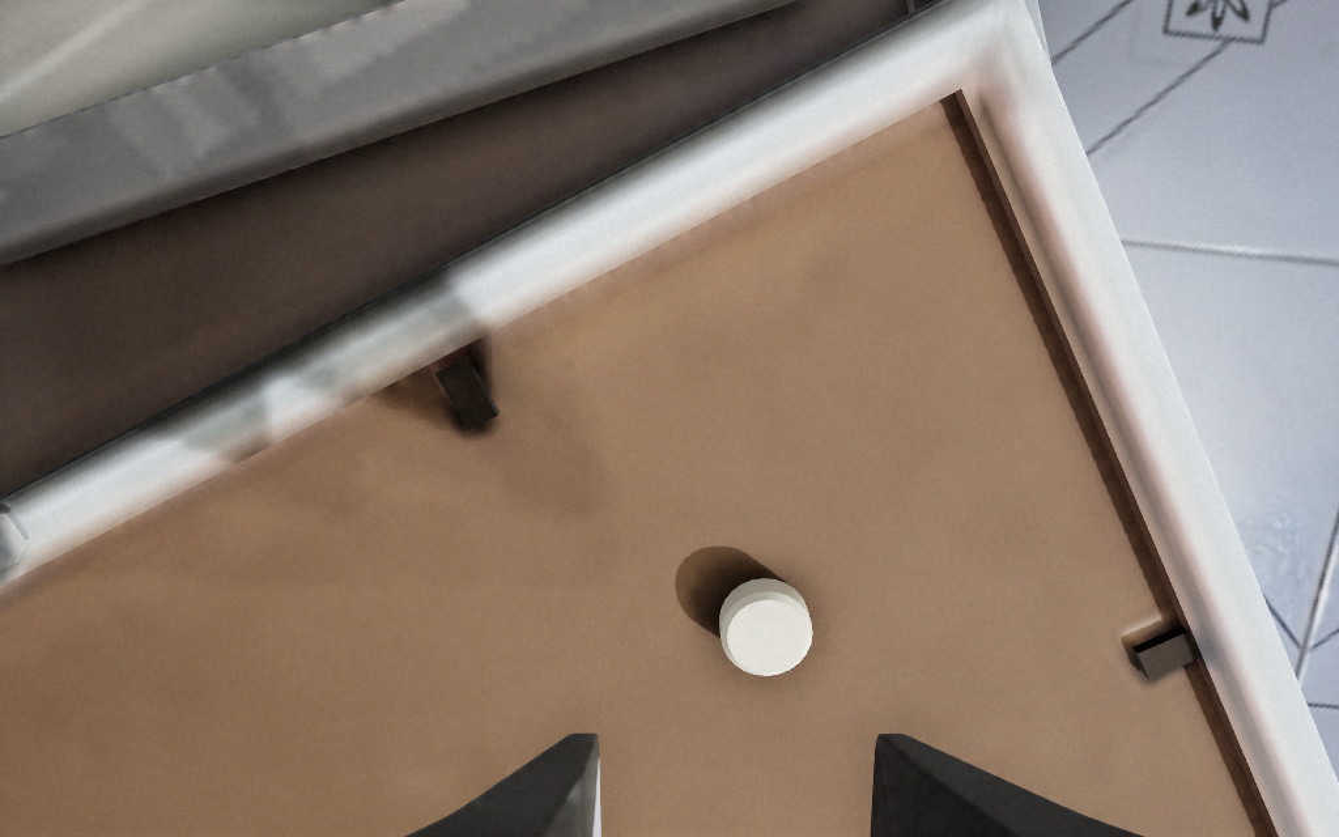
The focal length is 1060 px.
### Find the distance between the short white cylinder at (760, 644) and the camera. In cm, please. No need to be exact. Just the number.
13

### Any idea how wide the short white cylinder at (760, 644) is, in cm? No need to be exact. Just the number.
1

